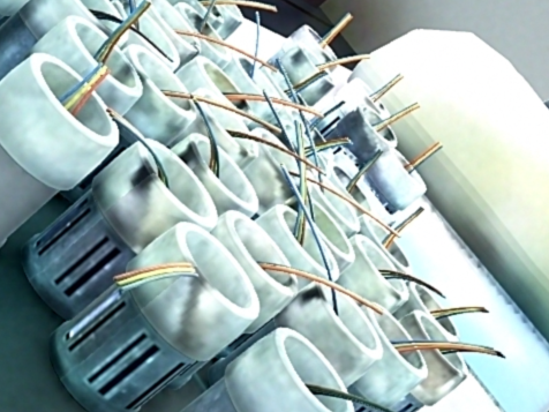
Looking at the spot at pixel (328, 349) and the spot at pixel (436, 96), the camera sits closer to the spot at pixel (328, 349).
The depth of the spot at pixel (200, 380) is 0.414 m.
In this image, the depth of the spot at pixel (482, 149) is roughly 1.015 m.
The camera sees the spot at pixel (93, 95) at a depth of 0.351 m.
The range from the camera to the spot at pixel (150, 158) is 0.371 m.
